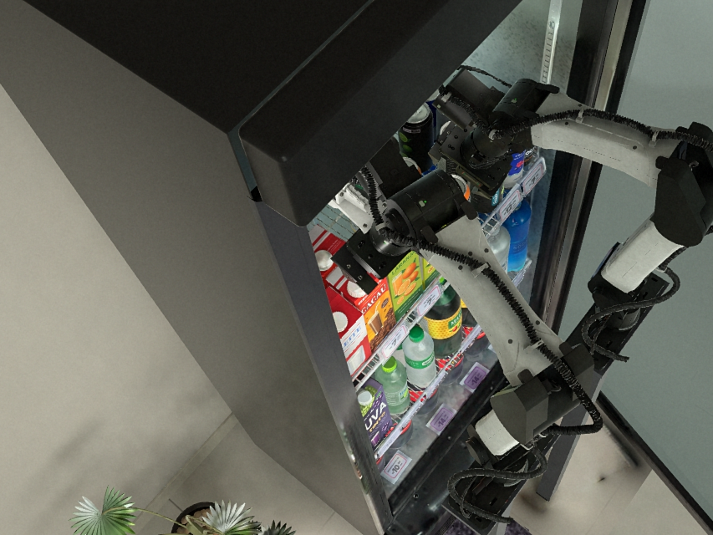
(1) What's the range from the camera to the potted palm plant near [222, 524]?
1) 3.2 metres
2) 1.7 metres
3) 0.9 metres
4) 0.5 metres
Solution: 2
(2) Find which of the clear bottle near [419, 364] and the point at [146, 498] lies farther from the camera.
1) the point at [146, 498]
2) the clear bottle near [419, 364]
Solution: 1
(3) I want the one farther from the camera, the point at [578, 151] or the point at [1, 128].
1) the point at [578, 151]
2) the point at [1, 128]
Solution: 2
